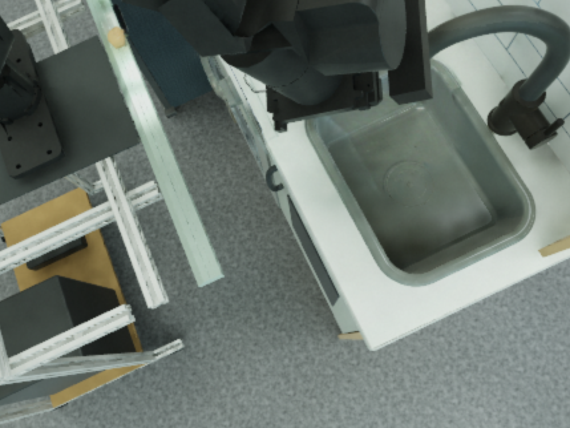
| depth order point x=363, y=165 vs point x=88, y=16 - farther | point x=88, y=16 |
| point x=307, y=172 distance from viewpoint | 547 mm |
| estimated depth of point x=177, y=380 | 1111 mm |
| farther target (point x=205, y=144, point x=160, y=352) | point x=205, y=144 |
